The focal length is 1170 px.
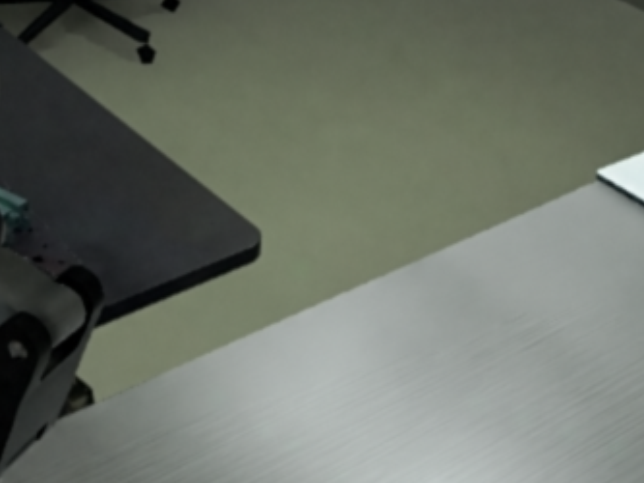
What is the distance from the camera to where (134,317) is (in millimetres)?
2298

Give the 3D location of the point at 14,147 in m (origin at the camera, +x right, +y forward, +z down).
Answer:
(-0.273, 1.022, -0.083)

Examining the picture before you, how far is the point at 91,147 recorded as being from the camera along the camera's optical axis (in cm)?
102.7

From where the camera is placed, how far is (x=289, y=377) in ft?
2.644

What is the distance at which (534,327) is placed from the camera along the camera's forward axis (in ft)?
2.840

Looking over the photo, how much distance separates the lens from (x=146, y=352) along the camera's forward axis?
2216 mm

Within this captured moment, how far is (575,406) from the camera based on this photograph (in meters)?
0.799

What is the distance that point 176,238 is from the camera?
36.19 inches

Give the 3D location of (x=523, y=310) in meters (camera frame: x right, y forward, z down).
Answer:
(0.147, 0.882, 0.049)

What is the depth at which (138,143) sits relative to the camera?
1036mm

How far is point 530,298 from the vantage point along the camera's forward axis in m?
0.894
